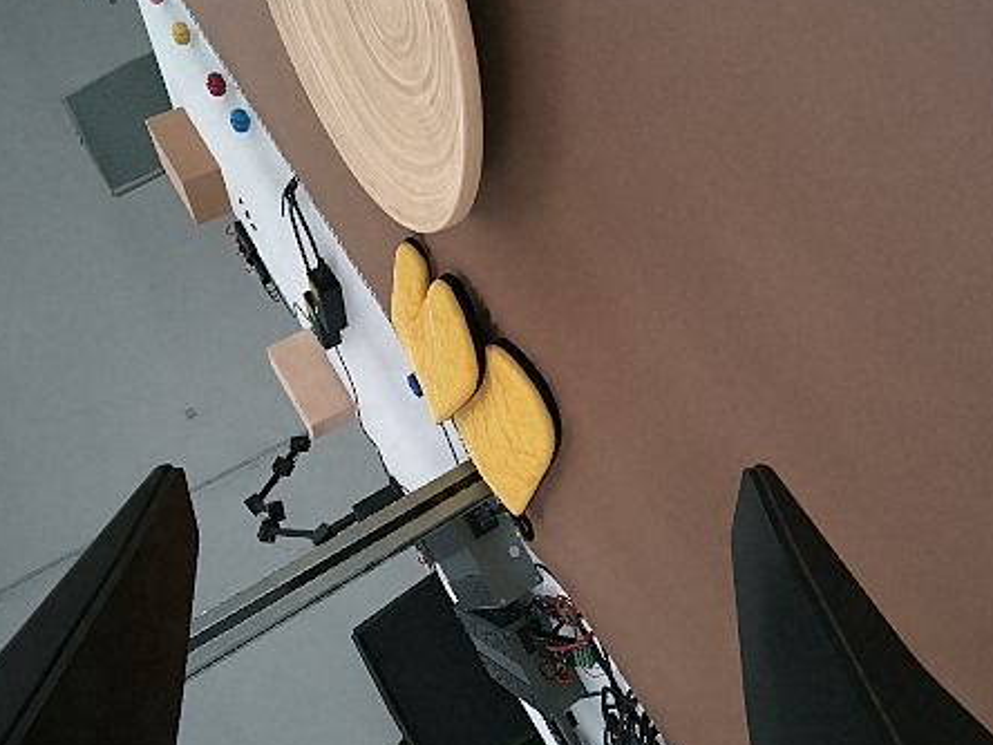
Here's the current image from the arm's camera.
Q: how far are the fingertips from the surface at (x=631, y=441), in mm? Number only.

445

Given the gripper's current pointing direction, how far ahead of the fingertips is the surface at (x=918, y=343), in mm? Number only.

176

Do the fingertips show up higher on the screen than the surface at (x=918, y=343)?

no

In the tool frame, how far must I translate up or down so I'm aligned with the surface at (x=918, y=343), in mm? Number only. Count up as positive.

-81

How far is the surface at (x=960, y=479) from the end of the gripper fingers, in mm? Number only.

274

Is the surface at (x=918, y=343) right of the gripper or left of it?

right

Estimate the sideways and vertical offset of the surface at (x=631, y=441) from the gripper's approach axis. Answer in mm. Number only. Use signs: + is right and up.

[96, -256]

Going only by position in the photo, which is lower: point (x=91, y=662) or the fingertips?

point (x=91, y=662)

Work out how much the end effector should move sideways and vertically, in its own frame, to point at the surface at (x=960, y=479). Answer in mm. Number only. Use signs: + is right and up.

[179, -130]

